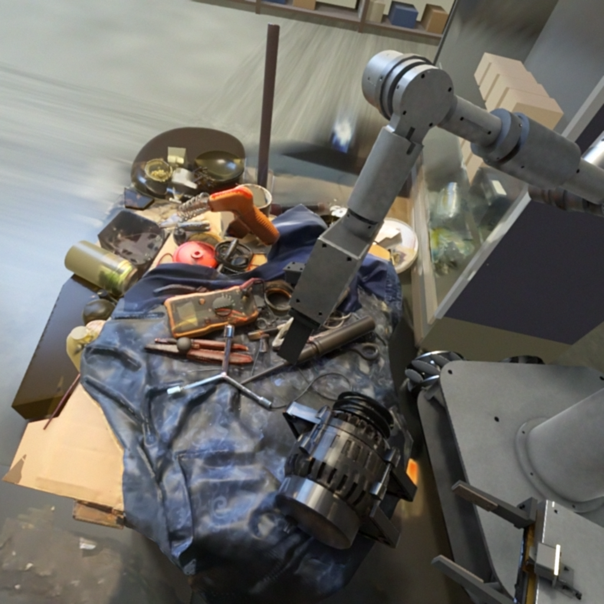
<question>Checking: how far is the orange multimeter at <206, 319> from my camera right now?</question>
<answer>About 26.3 in.</answer>
<question>The surface at <391, 282> is how far from the orange multimeter at <206, 319>?</question>
<answer>About 15.9 in.</answer>
<question>Depth reading at the olive tin at <96, 260>?</question>
<answer>About 43.2 in.</answer>
